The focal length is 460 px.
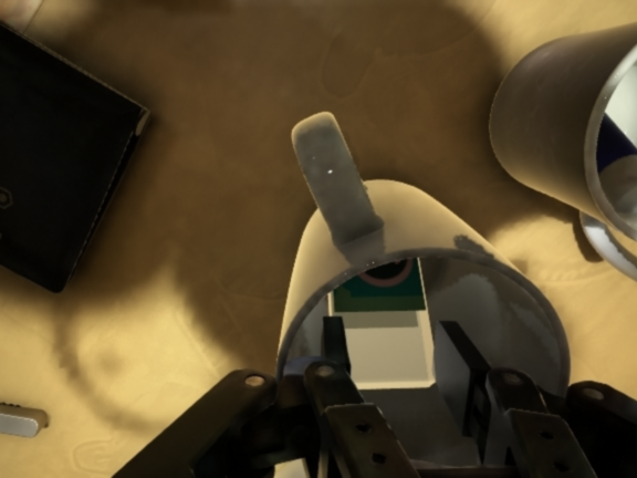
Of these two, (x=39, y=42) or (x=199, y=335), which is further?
(x=199, y=335)

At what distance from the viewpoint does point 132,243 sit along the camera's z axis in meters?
0.26

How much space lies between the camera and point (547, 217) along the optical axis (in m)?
0.25

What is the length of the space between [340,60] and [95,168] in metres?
0.13

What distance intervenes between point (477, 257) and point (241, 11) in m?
0.17

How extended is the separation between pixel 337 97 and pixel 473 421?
16.2 cm

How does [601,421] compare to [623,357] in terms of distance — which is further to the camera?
[623,357]

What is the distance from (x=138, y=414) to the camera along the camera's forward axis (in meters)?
0.29

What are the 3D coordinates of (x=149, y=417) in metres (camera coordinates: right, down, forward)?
(-0.108, 0.114, 0.292)

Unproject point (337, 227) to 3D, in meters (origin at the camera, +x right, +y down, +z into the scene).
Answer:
(0.006, -0.004, 0.143)

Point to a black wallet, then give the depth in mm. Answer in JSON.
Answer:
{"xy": [49, 162], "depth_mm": 223}

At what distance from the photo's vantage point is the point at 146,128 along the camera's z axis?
0.23 metres

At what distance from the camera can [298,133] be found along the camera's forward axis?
0.14 meters

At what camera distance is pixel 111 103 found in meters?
0.22

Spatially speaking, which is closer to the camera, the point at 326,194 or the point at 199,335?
the point at 326,194

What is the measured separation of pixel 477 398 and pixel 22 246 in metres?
0.23

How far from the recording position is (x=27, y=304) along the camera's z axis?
26.7 cm

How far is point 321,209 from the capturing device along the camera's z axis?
0.457 feet
